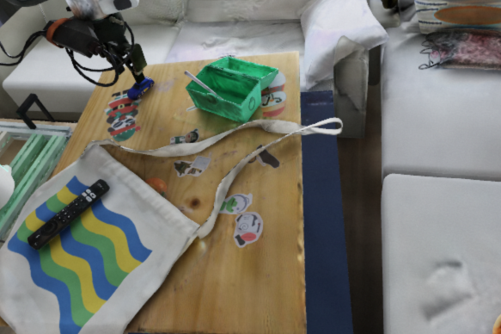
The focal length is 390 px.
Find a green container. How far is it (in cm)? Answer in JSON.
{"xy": [234, 74], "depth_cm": 80.9}
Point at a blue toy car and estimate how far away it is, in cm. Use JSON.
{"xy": [141, 89], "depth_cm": 89.6}
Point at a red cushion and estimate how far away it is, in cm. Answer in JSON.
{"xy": [484, 46], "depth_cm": 148.2}
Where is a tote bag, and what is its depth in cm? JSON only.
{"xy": [123, 249], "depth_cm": 64.0}
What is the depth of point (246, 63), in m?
0.88
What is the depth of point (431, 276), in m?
1.01
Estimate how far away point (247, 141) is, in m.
0.76
